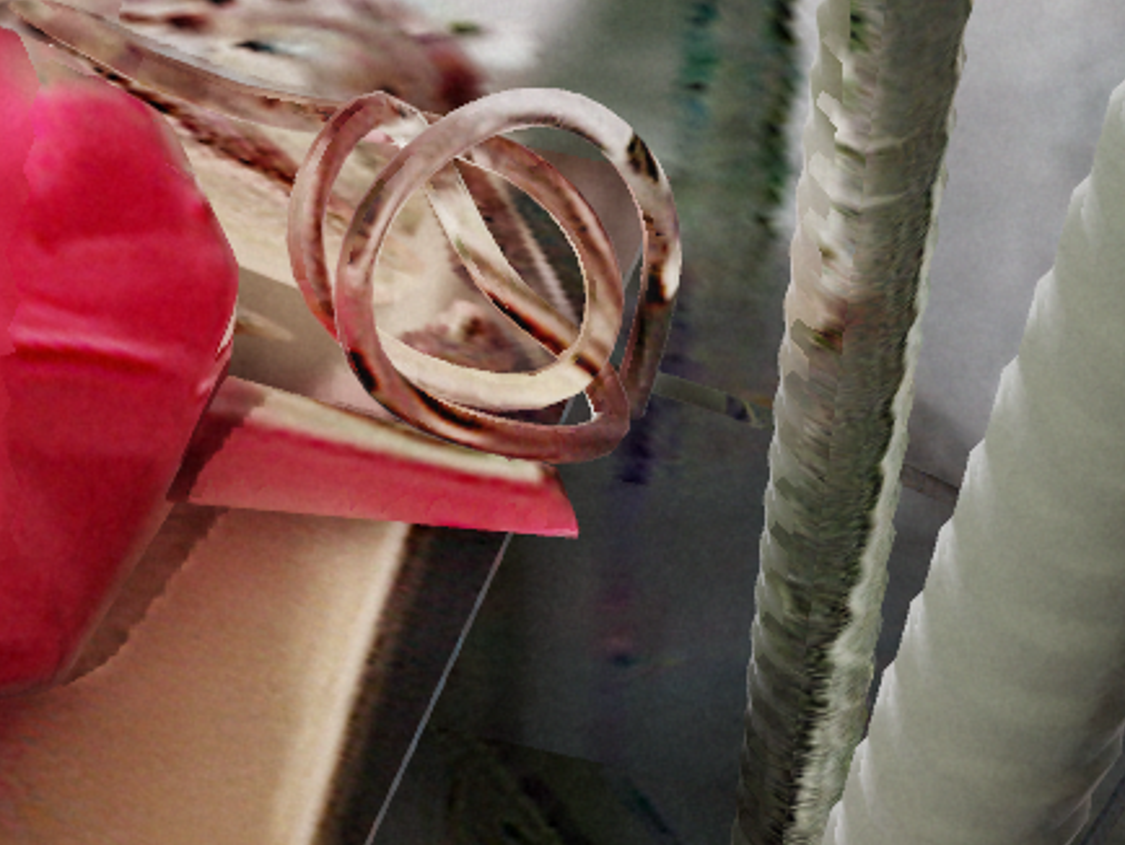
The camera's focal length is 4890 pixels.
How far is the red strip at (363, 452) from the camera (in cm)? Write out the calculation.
Actual span: about 6.5 cm
Opposite edges: (194, 438), (556, 470)
Span in pixels = sqrt((556 - 194)^2 + (470 - 438)^2) = 363 px
Depth = focal length * actual span / span in pixels = 4890 * 6.5 / 363 = 87.6 cm
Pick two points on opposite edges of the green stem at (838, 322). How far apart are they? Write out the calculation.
Actual span: about 2.4 cm
Opposite edges: (785, 315), (922, 335)
Span in pixels = sqrt((922 - 785)^2 + (335 - 315)^2) = 138 px
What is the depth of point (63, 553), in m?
0.850
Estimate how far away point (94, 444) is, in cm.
85.3
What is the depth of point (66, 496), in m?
0.850
